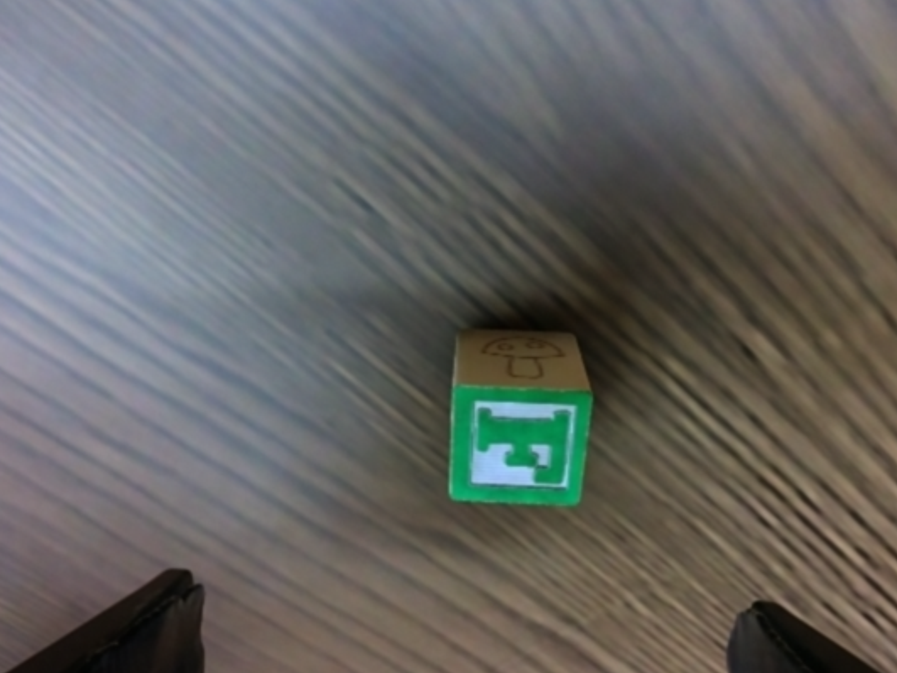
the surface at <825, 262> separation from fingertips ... 4.8 inches.
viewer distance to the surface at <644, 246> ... 6.4 inches.
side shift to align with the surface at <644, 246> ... Right: 1.6 inches.
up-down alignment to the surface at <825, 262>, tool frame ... Up: 1.1 inches.
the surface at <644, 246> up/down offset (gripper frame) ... Up: 1.2 inches.
